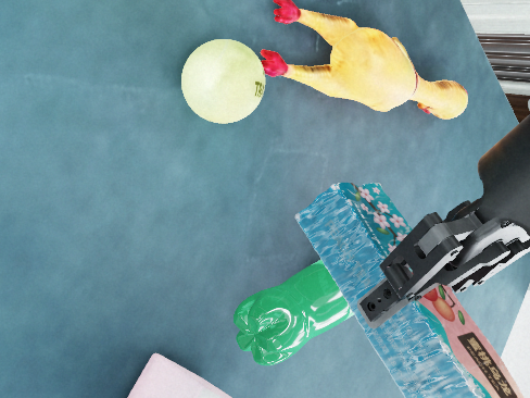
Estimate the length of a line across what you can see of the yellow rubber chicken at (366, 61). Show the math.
Physical size ~ 7.2 cm
Opposite edges: (354, 99), (377, 29)
Size in the image = sqrt((377 - 354)**2 + (99 - 29)**2) = 74 px
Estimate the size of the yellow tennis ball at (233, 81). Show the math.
Physical size ~ 6.5 cm
Opposite edges: (181, 81), (265, 81)
Size in the image = 265 - 181 = 84 px
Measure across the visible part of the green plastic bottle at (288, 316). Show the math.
Physical size ~ 5.8 cm
Opposite edges: (271, 287), (305, 344)
Size in the image = sqrt((305 - 271)**2 + (344 - 287)**2) = 66 px
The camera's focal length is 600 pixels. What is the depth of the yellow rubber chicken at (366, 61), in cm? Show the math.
Depth = focal length * physical size / size in the image = 600 * 7.2 / 74 = 58.4 cm
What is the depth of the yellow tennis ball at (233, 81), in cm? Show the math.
Depth = focal length * physical size / size in the image = 600 * 6.5 / 84 = 46.4 cm
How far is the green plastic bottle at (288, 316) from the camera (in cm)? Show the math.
Depth = focal length * physical size / size in the image = 600 * 5.8 / 66 = 52.7 cm
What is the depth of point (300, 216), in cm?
46.8
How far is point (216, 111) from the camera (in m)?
0.459
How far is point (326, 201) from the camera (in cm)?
45.3
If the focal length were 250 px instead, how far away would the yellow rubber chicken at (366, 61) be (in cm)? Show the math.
Depth = focal length * physical size / size in the image = 250 * 7.2 / 74 = 24.3 cm
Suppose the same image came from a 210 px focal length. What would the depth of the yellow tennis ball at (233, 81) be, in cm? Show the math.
Depth = focal length * physical size / size in the image = 210 * 6.5 / 84 = 16.2 cm
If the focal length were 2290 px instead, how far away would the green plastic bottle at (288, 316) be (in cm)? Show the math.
Depth = focal length * physical size / size in the image = 2290 * 5.8 / 66 = 201.2 cm
